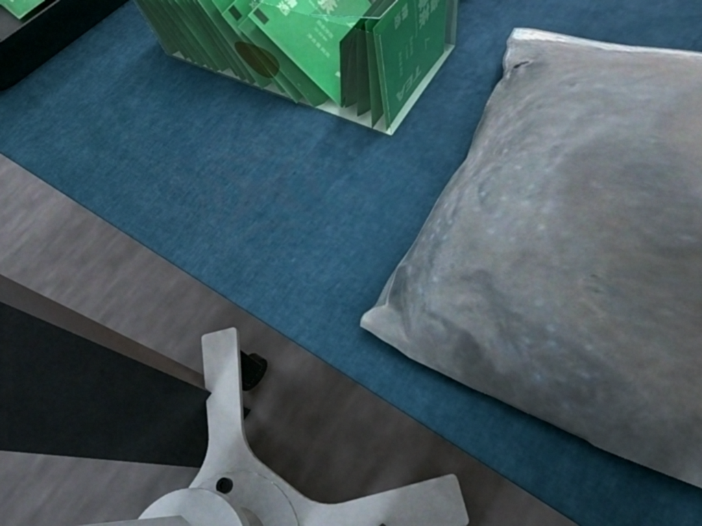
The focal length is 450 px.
Along the viewing direction, how far away is the spot at (x=373, y=420)?
93.7 cm
Straight-line distance, the spot at (x=30, y=489) to the clear plastic box @ (x=411, y=47)?
119.4 cm
What's the depth to the spot at (x=30, y=489)?
98.8 cm
Which would the camera see as farther away: the spot at (x=53, y=64) or the clear plastic box @ (x=411, y=47)?
The spot at (x=53, y=64)
